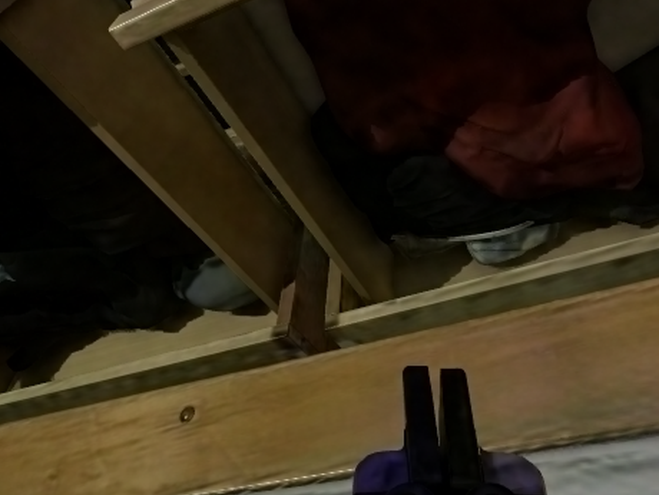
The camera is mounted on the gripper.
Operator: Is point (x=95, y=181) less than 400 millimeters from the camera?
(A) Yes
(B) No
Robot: (B) No
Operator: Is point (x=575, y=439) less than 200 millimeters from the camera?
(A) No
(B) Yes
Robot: (A) No
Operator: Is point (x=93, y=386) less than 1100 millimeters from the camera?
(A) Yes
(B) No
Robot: (A) Yes
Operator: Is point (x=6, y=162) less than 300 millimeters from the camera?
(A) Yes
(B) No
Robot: (B) No
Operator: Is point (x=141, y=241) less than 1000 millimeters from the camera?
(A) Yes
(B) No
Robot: (A) Yes
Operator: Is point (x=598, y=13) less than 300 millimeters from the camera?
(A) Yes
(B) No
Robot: (B) No
